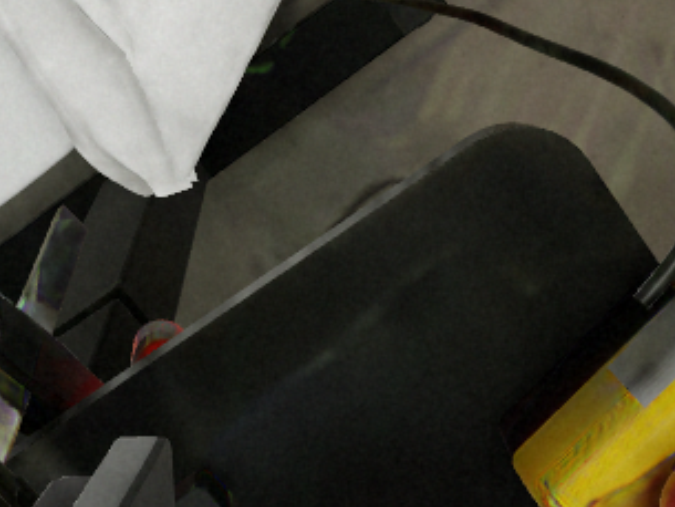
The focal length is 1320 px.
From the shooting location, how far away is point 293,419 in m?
0.438

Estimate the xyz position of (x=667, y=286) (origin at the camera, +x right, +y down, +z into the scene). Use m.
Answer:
(0.102, 0.010, 0.401)

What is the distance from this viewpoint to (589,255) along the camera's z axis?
1.380 ft

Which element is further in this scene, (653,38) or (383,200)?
(653,38)

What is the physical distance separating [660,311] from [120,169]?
0.240 m

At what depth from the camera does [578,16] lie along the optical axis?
48.66 inches

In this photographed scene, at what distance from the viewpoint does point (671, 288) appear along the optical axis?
0.404 meters

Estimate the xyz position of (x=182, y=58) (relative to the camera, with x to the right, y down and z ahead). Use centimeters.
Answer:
(-6.0, -7.6, 51.5)

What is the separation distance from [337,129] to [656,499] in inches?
35.91

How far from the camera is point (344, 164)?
128.2 centimetres

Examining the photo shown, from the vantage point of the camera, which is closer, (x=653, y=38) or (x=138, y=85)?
(x=138, y=85)

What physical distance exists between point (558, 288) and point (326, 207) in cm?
87.7

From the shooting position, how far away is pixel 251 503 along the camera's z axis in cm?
44.8

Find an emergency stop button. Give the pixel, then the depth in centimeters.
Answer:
[640, 437], 37.9 centimeters

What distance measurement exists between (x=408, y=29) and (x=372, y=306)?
77.9cm

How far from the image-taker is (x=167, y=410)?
0.436 metres

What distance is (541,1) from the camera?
1231 mm
